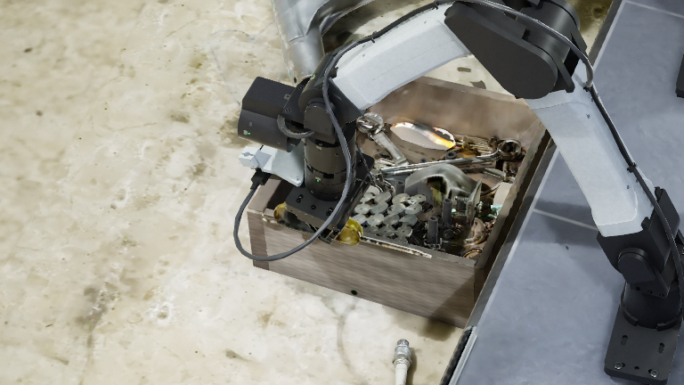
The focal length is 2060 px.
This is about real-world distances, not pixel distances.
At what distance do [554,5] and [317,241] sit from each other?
541 millimetres

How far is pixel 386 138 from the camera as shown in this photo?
2.666 metres

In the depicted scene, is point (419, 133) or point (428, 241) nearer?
point (428, 241)

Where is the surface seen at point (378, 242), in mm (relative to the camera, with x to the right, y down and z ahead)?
(41, 58, 2368)

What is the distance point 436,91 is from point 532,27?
610mm

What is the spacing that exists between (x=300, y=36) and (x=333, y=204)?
52.3 cm

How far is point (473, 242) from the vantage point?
253.7 cm

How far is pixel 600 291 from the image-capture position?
7.528 ft

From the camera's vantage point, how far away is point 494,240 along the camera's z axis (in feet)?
7.958

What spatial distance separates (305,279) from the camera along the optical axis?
2.530 m

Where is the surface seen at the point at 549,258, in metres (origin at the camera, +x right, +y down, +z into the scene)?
(0.235, 0.075, 2.326)

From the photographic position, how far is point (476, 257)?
2.525 metres

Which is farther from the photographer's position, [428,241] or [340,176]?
[428,241]

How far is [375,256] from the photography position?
8.037ft

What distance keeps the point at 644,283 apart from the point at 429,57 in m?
0.338

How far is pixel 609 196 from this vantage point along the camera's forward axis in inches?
83.60

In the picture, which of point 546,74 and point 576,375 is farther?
point 576,375
